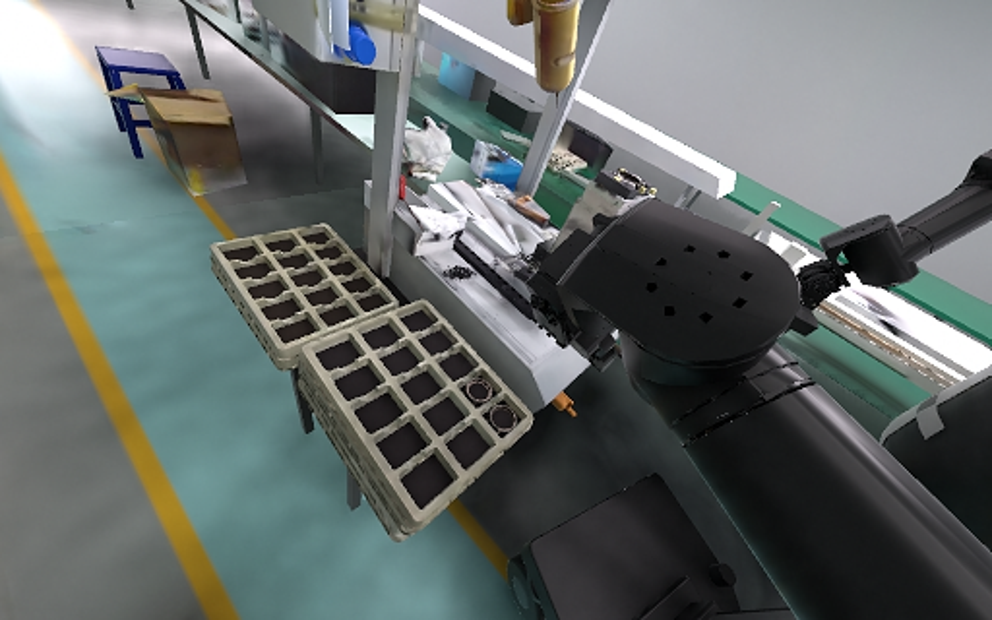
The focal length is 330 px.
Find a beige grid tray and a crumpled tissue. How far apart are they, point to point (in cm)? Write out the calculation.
Beige grid tray: at (440, 438), depth ≈ 45.1 cm
Crumpled tissue: at (427, 155), depth ≈ 107.4 cm
Difference in the image plane ≈ 69.7 cm
Depth difference = 107.4 - 45.1 = 62.3 cm
Distance = √(difference in the image plane² + depth difference²) = √(69.7² + 62.3²) = 93.5 cm
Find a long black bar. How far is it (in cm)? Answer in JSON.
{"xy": [516, 295], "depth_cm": 63.9}
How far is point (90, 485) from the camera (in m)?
0.928
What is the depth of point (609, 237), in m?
0.185
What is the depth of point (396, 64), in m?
0.466
